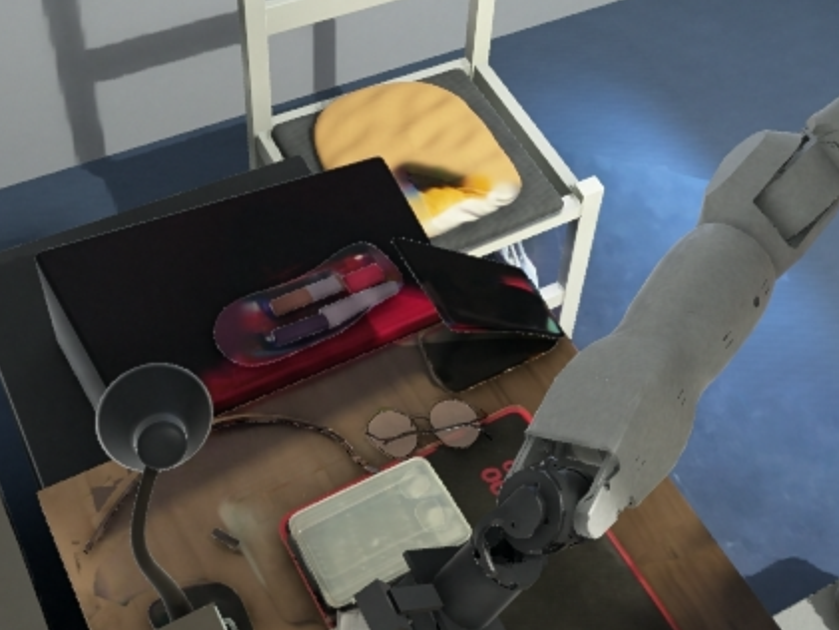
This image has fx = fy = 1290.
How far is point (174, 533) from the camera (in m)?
1.318
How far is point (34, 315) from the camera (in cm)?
168.7
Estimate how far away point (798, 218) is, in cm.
123.6
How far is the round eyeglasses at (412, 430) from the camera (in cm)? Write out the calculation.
Actual span ≈ 12.8 cm
Edge pixels: (368, 437), (483, 419)
Apparent span = √((483 − 368)² + (437 − 419)²) = 116 px
Depth = focal length × actual span ÷ apparent span = 1290 × 12.8 ÷ 116 = 142.3 cm
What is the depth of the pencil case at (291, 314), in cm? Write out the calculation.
Actual span ≈ 23.4 cm
Edge pixels: (219, 350), (394, 264)
Apparent span = √((394 − 219)² + (350 − 264)²) = 195 px
Depth = focal length × actual span ÷ apparent span = 1290 × 23.4 ÷ 195 = 154.8 cm
